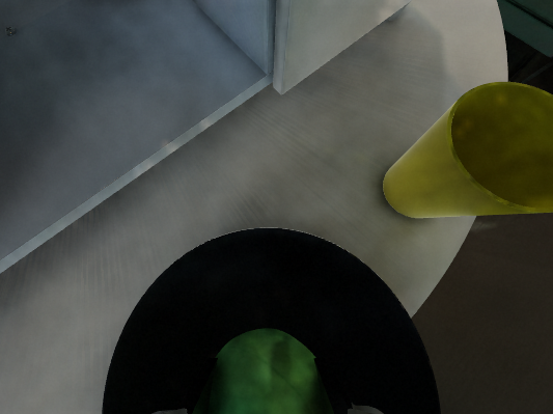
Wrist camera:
- Does the yellow cup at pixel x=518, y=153 lie left or right of the jaws?
- right
- Up or down, in the image from the gripper's camera, to point the fingers at the yellow cup?
- up
